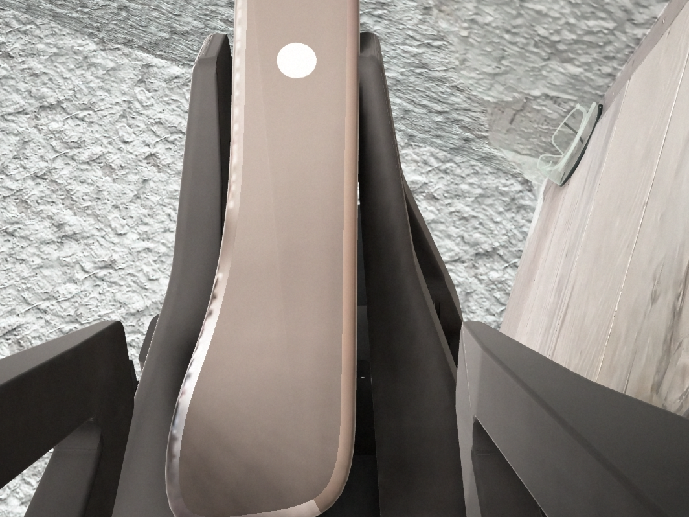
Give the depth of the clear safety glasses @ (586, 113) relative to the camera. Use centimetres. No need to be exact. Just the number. 101
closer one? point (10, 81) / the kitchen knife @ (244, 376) kitchen knife @ (244, 376)
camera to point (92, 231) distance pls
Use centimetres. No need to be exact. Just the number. 133
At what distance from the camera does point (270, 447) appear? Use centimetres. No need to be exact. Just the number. 10
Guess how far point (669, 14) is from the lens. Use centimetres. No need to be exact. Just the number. 79
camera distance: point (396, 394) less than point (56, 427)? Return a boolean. False
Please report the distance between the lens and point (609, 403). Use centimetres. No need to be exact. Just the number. 7
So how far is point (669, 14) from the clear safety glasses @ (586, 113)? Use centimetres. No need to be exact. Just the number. 22
